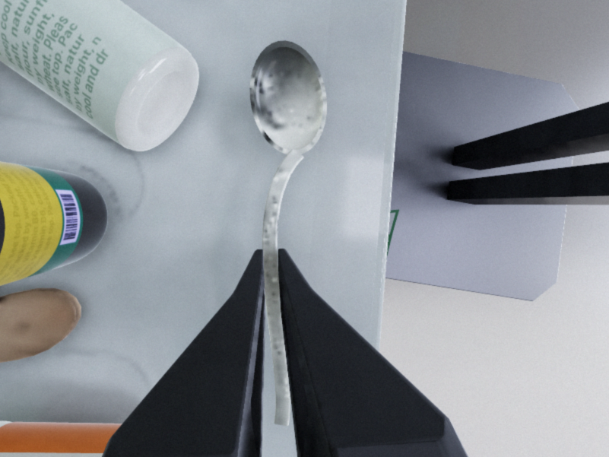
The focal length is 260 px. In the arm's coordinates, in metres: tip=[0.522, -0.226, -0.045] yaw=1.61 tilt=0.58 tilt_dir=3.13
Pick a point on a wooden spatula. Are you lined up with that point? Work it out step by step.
Wooden spatula: pixel (22, 318)
Spot straight below the gripper: (267, 245)
Offset right in the picture: about -0.129 m
Offset up in the picture: about -0.030 m
Picture right, in the arm's axes = (cos(yaw), sin(yaw)) = (cos(1.61), sin(1.61)) = (-0.039, 0.999)
Picture up, in the arm's axes = (-sin(yaw), cos(yaw)) = (-0.999, -0.039)
Move = offset right * picture right + offset up * picture up = -0.129 * (-0.039, 0.999) + (-0.030) * (-0.999, -0.039) = (0.035, -0.128) m
New position = tip + move = (0.522, -0.226) + (0.035, -0.128) = (0.557, -0.354) m
Distance to move = sqrt(0.035^2 + (-0.128)^2) = 0.133 m
Lined up (within 0.02 m)? 0.133 >= 0.02, so no
